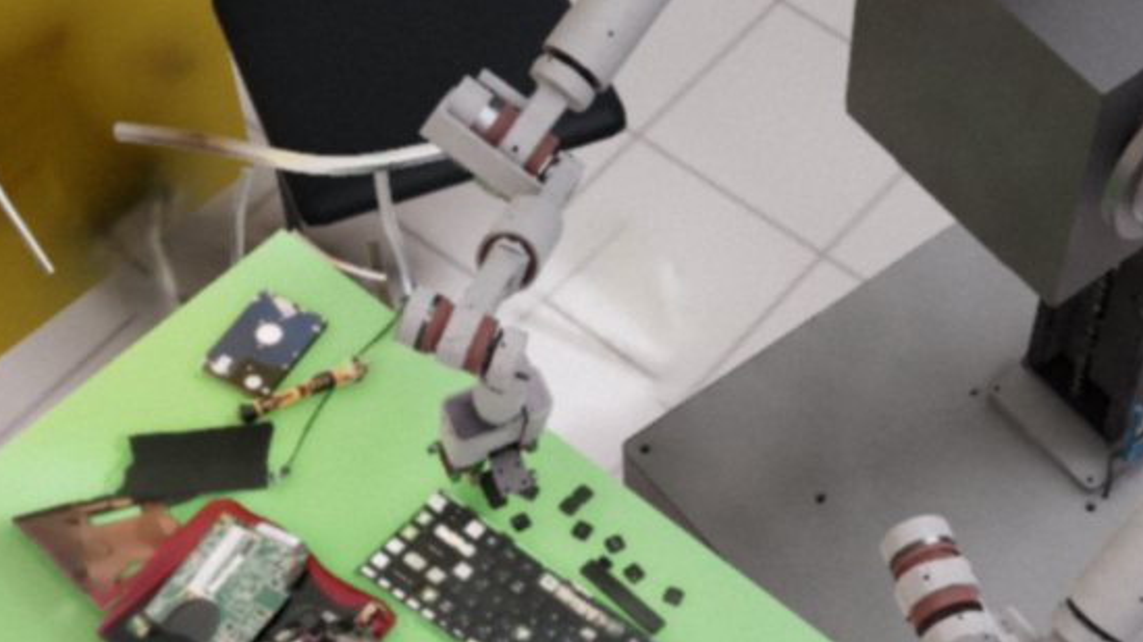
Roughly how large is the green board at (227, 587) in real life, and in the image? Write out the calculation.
Real size ~ 12.7 cm
Endpoints: (187, 638), (277, 526)
Apparent size = sqrt((277 - 187)**2 + (638 - 526)**2) = 144 px
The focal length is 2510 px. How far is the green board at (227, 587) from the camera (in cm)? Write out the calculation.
Depth = focal length * real size / apparent size = 2510 * 12.7 / 144 = 221.4 cm
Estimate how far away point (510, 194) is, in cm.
214.0
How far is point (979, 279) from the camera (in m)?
2.823
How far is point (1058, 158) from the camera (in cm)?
195.0
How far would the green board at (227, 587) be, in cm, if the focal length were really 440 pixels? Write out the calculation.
Depth = focal length * real size / apparent size = 440 * 12.7 / 144 = 38.8 cm
